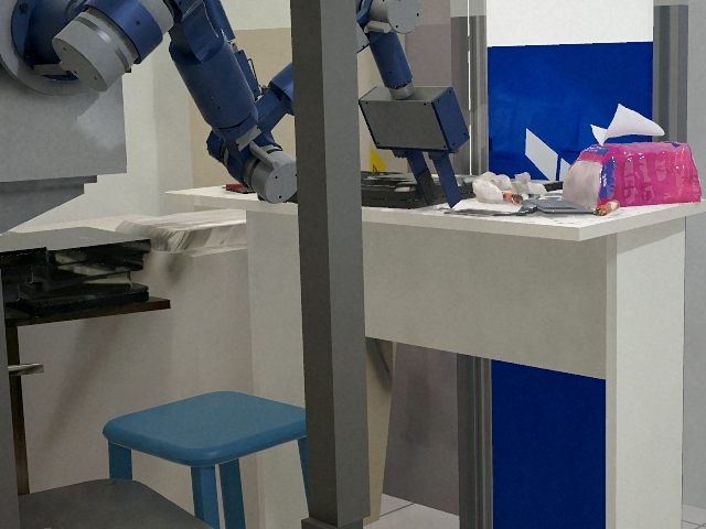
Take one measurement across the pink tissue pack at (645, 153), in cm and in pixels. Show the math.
Actual size: about 17.1 cm
Edge pixels: (578, 158), (691, 151)
Size in the image = sqrt((691 - 578)^2 + (158 - 151)^2) = 113 px
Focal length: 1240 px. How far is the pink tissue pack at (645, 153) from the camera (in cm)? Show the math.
Distance from the camera = focal length * actual size / size in the image = 1240 * 17.1 / 113 = 187.6 cm
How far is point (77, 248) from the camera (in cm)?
230.6
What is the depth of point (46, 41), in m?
1.38
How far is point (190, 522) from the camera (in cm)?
180.6
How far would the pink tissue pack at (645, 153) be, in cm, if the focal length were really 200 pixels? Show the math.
Distance from the camera = focal length * actual size / size in the image = 200 * 17.1 / 113 = 30.3 cm
